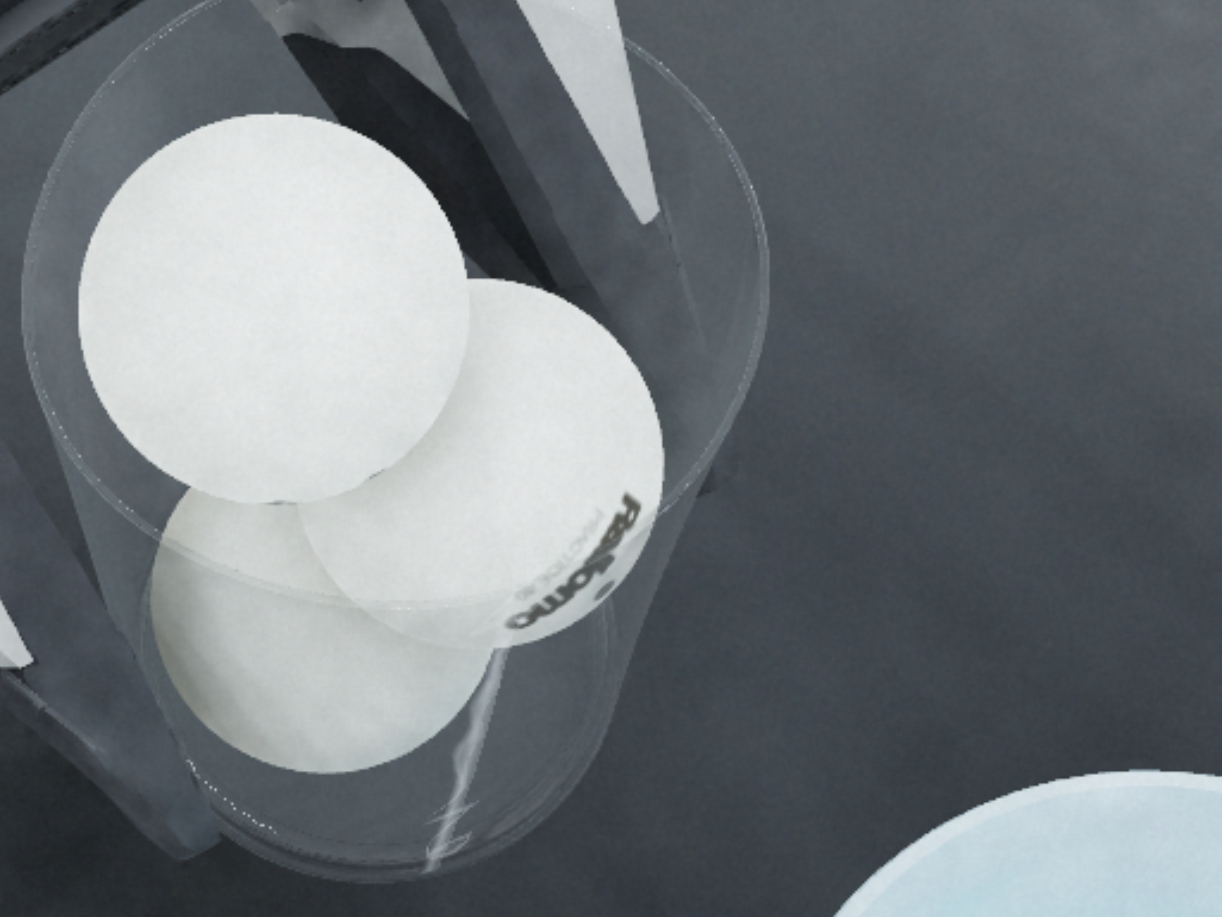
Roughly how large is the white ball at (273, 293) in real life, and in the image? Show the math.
Real size ≈ 3.9 cm
Edge pixels: (273, 114), (273, 504)
Size in pixels = 504 - 114 = 390 px
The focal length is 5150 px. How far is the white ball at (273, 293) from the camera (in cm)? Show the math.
Distance = focal length * real size / size in pixels = 5150 * 3.9 / 390 = 51.5 cm
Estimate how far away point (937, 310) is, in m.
0.731
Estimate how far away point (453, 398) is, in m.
0.530
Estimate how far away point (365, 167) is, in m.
0.509
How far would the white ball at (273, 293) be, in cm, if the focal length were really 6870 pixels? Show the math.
Distance = focal length * real size / size in pixels = 6870 * 3.9 / 390 = 68.7 cm
